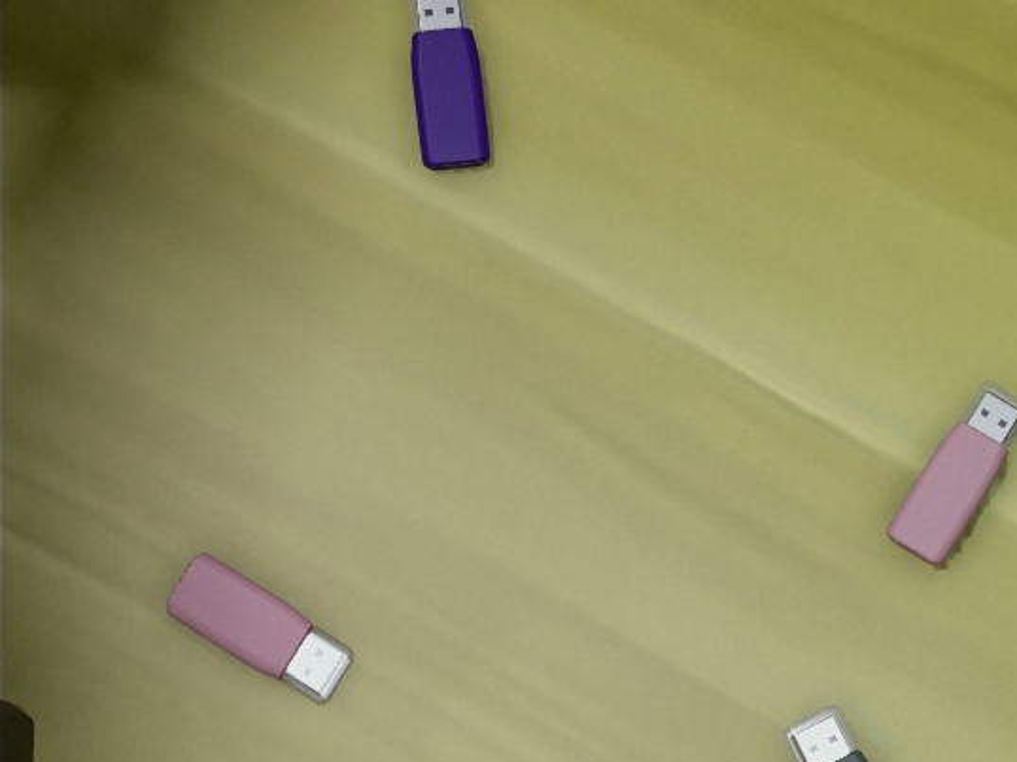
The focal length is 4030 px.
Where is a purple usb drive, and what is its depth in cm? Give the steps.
Position in the image: (465, 137)
Opposite edges: (441, 28), (457, 167)
Size in the image = √((457 − 441)² + (167 − 28)²) = 140 px
Physical size ≈ 4.1 cm
Distance from the camera = focal length × physical size / size in the image = 4030 × 4.1 / 140 = 118.0 cm
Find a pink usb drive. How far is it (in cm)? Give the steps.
Position in the image: (239, 615)
Opposite edges: (180, 578), (296, 652)
Size in the image = √((296 − 180)² + (652 − 578)²) = 138 px
Physical size ≈ 3.9 cm
Distance from the camera = focal length × physical size / size in the image = 4030 × 3.9 / 138 = 113.9 cm
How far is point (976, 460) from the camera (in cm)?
113.7
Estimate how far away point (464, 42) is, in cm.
116.2
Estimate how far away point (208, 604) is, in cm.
113.6
